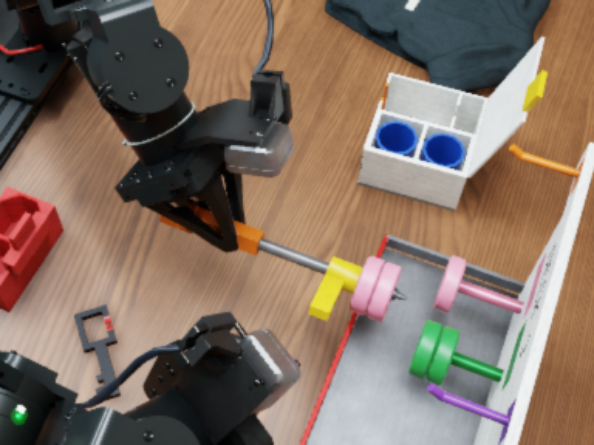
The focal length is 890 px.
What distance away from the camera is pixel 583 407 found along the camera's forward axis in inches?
32.61

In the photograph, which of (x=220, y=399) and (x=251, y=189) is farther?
(x=251, y=189)

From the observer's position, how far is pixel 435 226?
0.925 m

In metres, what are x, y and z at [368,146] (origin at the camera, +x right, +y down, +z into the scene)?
(0.072, -0.077, 0.896)

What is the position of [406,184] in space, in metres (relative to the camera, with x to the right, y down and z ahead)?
(0.112, -0.039, 0.921)

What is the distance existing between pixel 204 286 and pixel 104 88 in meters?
0.351

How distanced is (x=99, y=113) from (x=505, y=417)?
0.597 metres

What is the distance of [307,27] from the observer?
1.064 m

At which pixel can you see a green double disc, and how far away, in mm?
(430, 329), 697 mm

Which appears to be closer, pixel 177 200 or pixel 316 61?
pixel 177 200

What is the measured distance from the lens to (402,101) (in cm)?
97.4

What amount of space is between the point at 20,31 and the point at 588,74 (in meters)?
0.651

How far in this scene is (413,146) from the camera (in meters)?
0.902

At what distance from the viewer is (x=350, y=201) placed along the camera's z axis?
36.89 inches

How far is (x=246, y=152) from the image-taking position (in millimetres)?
630

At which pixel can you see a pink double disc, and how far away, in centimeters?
(384, 289), 68.5 centimeters

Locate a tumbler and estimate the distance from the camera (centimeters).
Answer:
(444,156), 93.9 centimeters

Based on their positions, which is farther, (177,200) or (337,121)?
(337,121)

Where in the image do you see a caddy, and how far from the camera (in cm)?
(10, 220), 89.8 cm

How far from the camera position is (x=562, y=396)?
32.80 inches

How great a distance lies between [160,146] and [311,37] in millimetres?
444

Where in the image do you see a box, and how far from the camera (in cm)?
(424,112), 97.7 cm
